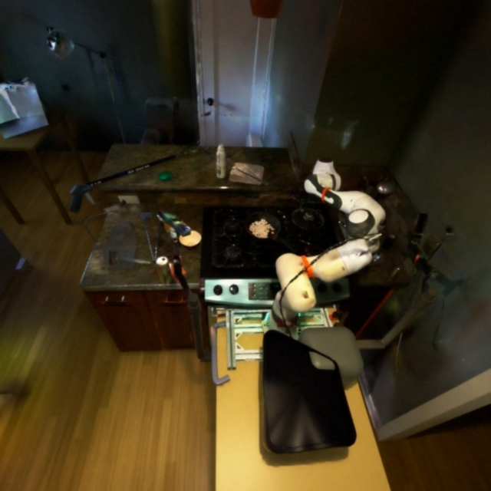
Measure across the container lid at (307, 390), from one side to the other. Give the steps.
Physical size: about 28.2 cm
Edge pixels: (263, 393), (344, 389)
Size in pixels = sqrt((344 - 263)^2 + (393 - 389)^2) = 81 px
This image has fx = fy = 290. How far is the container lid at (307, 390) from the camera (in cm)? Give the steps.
Distance = focal length * physical size / size in pixels = 290 * 28.2 / 81 = 101.0 cm
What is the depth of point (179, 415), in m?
1.829
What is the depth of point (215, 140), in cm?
322.5
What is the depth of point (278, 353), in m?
1.074
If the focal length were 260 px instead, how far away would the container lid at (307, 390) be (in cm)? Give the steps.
Distance = focal length * physical size / size in pixels = 260 * 28.2 / 81 = 90.5 cm
